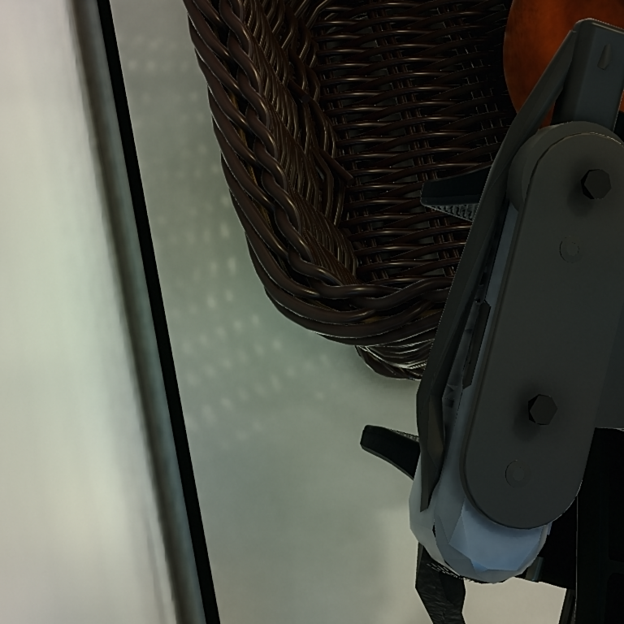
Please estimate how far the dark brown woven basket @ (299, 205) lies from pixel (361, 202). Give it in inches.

About 2.1 inches

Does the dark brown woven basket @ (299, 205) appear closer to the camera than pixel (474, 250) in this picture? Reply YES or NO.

NO

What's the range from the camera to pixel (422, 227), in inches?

About 26.5 inches

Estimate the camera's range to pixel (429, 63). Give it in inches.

About 27.3 inches

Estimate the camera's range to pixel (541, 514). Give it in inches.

About 16.4 inches

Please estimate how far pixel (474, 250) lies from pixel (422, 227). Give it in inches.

About 9.9 inches

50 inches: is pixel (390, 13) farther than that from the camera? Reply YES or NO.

NO

